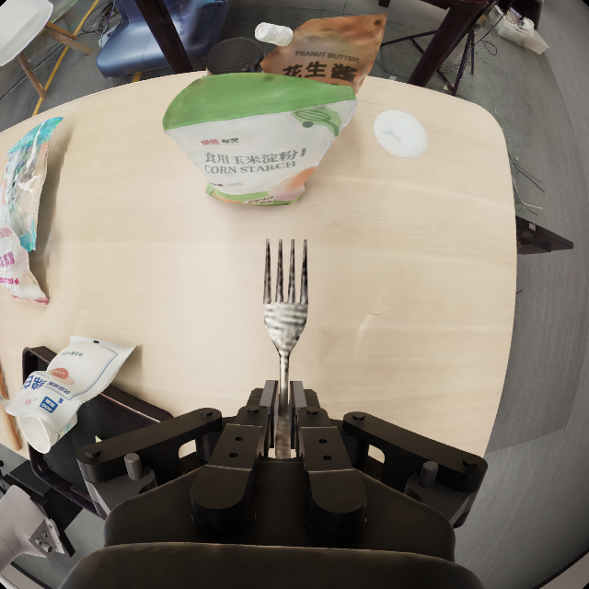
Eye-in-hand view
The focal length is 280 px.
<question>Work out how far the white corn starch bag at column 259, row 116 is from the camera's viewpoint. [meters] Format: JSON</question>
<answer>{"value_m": 0.172}</answer>
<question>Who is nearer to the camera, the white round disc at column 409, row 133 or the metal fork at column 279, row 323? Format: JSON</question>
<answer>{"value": "metal fork"}</answer>
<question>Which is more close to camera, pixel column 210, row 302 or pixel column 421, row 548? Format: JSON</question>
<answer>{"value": "pixel column 421, row 548"}</answer>
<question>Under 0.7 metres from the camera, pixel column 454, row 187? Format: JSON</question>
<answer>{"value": true}</answer>
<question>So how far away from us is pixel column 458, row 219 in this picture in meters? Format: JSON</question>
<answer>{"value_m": 0.327}</answer>
